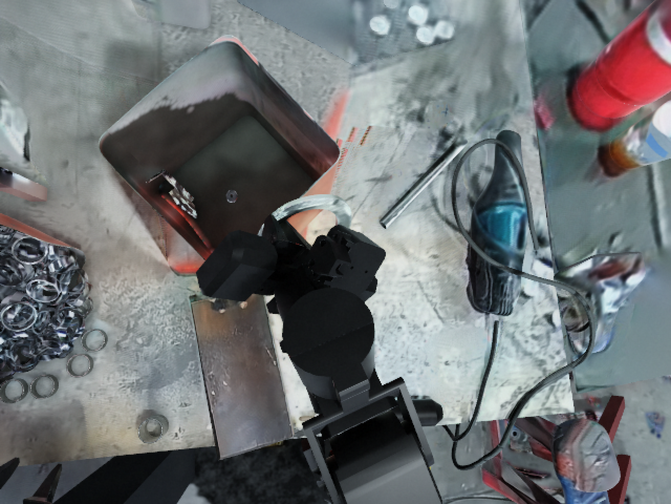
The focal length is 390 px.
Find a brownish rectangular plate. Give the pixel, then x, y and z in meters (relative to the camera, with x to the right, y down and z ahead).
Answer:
[231, 377], at (-0.174, 0.208, 0.655)

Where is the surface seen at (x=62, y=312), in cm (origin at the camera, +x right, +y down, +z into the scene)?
(-46.0, 10.1, 66.3)

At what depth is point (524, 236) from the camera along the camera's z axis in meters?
0.72

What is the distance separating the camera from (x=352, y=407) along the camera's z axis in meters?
0.26

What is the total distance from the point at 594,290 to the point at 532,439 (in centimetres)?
50.2

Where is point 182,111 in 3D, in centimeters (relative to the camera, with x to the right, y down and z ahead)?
(-23.5, -21.6, 60.7)

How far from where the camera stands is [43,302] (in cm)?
64.1

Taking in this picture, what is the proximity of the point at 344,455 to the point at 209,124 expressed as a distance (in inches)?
23.52

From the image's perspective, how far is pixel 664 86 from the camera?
728 millimetres

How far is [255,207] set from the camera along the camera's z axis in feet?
2.40

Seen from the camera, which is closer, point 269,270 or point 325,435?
point 325,435

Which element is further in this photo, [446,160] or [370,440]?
[446,160]

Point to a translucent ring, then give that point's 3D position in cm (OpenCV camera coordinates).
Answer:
[318, 201], at (-1.9, -5.5, 42.3)

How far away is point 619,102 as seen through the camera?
79.5cm

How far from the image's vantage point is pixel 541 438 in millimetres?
1000

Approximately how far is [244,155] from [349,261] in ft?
1.68

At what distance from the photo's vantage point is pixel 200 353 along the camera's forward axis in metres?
0.66

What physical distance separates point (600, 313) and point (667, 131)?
0.35 meters

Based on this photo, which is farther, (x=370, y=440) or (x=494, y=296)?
(x=494, y=296)
